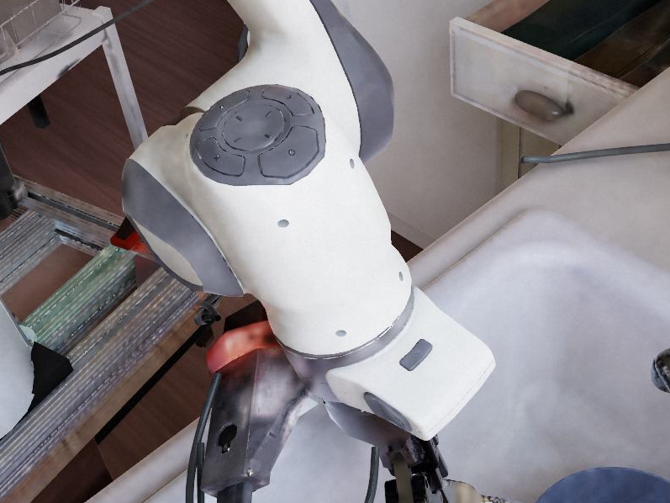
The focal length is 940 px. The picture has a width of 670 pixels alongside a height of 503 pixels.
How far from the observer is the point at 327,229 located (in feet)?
1.501

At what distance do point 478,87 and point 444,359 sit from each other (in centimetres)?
94.2

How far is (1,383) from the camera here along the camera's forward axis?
81.3 cm

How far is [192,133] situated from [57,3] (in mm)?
2014

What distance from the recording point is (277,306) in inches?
19.53

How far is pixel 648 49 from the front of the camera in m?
1.352

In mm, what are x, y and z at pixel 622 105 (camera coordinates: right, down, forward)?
(320, -162, 1046)

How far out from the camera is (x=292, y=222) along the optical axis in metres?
0.449

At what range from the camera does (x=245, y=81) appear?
1.795ft

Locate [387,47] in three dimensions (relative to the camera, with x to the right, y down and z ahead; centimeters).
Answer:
(10.1, -39.5, 183.5)

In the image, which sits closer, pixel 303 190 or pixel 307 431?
pixel 303 190

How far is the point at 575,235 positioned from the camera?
866 mm

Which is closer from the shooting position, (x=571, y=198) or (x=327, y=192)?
(x=327, y=192)

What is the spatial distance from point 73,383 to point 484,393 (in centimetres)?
39.1

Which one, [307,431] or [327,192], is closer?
[327,192]

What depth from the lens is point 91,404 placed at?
0.890 meters

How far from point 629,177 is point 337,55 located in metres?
0.495

